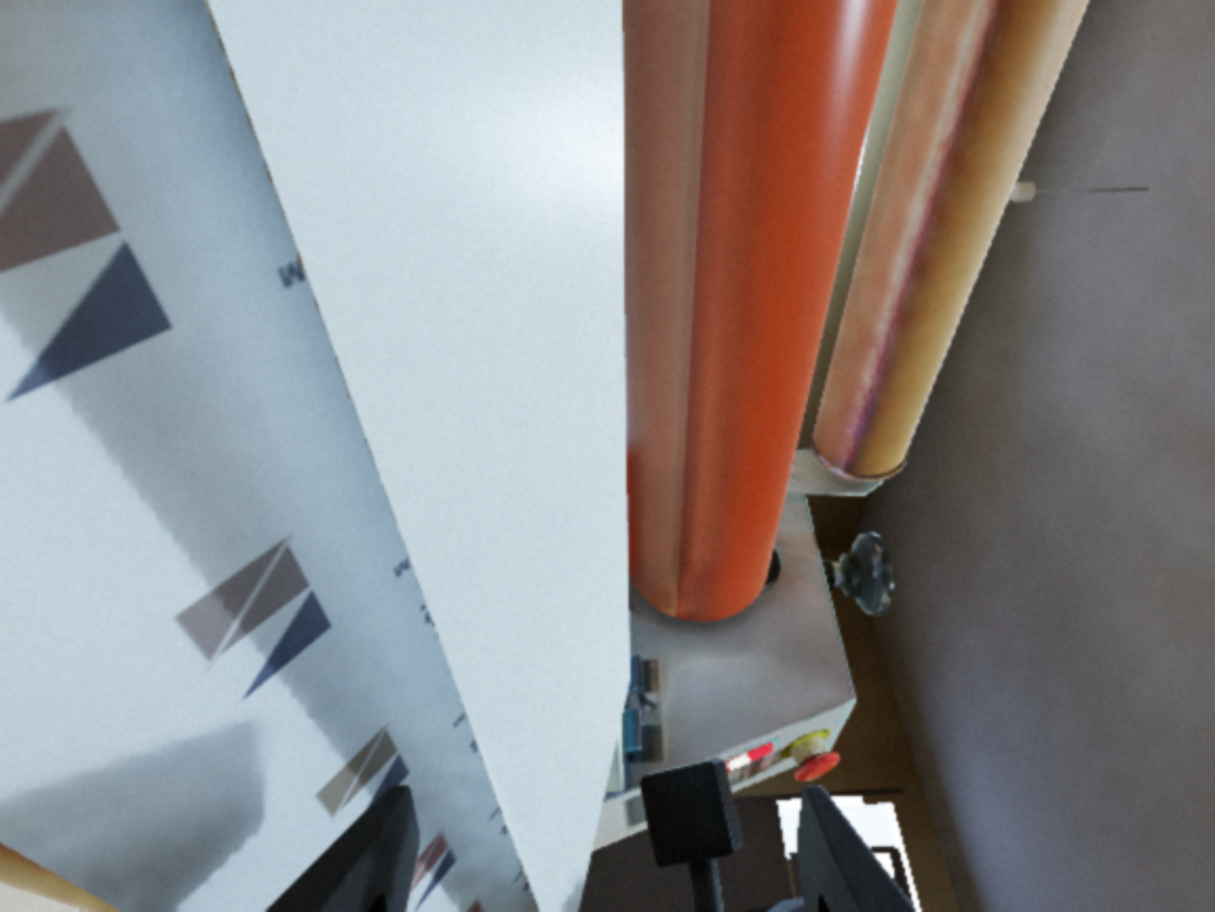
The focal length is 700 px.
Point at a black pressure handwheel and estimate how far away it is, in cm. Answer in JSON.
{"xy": [868, 571], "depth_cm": 62.6}
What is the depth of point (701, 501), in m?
0.46
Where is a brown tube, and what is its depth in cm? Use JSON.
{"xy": [952, 129], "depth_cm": 41.5}
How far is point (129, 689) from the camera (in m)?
0.09
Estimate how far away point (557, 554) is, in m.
0.16
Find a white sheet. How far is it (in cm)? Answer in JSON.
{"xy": [456, 338], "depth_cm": 8.8}
